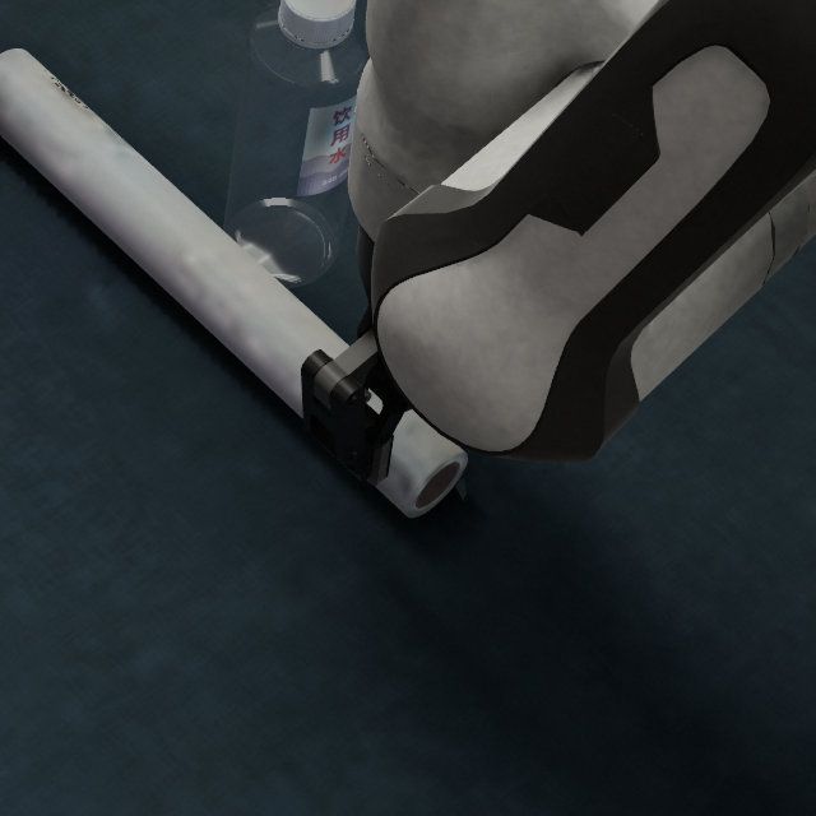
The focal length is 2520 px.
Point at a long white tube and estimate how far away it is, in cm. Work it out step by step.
Pixel: (160, 231)
Opposite edges: (131, 257), (187, 197)
Apparent size = √((187 - 131)² + (257 - 197)²) = 82 px
True size ≈ 3.8 cm
Depth = focal length · true size / apparent size = 2520 · 3.8 / 82 = 116.8 cm
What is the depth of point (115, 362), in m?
1.167
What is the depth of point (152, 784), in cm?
105.7
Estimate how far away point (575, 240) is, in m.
0.729
